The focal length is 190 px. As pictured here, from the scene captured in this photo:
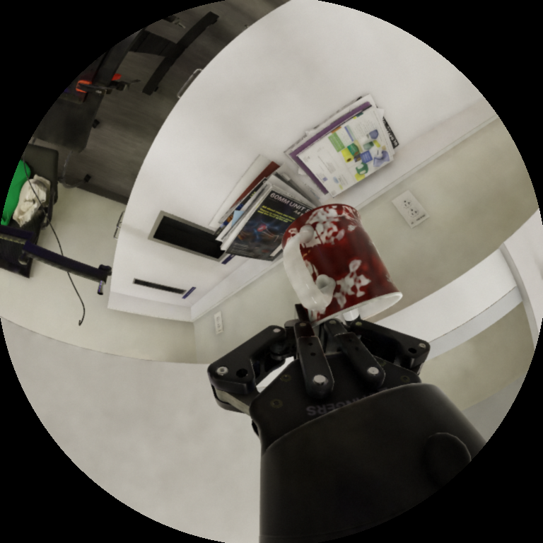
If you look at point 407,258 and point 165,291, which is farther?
point 165,291

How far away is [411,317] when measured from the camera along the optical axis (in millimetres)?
173

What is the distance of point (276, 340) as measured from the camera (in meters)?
0.11

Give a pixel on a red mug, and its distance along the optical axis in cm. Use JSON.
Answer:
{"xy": [317, 271], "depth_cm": 14.2}

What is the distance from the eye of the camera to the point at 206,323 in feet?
3.57

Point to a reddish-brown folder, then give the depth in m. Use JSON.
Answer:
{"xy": [273, 165], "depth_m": 0.476}

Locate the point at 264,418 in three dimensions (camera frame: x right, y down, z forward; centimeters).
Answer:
(-0.3, 5.5, 5.6)

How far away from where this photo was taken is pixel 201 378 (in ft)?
0.66

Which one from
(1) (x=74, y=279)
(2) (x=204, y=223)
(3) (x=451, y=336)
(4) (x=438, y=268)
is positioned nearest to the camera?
(3) (x=451, y=336)

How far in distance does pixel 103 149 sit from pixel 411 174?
1784 millimetres

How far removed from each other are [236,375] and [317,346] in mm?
44

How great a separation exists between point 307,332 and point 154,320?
120.4cm

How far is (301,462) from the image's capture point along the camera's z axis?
0.03 m

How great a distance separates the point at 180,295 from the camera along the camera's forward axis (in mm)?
1054

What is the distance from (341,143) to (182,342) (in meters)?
1.30

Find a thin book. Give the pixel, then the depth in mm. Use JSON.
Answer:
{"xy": [339, 170], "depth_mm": 490}

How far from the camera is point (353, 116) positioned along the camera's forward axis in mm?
340

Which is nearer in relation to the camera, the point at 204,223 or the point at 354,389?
the point at 354,389

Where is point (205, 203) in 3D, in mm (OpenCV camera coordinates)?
(-212, -219, 556)

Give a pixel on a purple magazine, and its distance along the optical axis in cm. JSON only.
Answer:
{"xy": [343, 119], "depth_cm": 35.5}

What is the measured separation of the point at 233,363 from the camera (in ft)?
0.28
